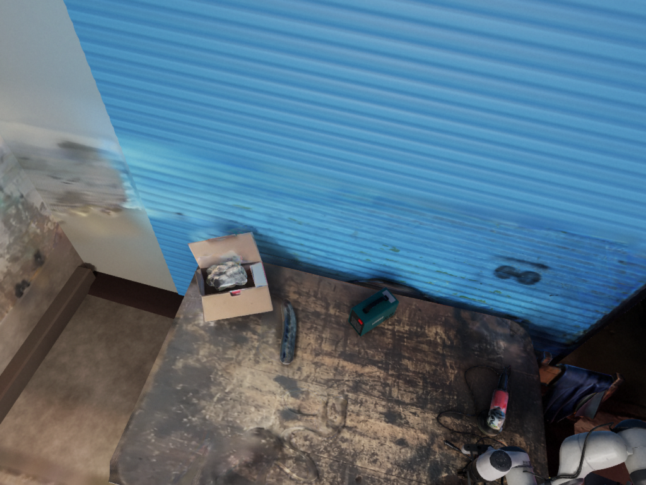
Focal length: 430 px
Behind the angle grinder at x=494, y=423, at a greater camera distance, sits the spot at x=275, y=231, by 0.4 meters.
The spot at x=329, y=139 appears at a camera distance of 1.7 meters.
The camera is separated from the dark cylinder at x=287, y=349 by 2.0 meters.
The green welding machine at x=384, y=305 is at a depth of 2.1 meters.
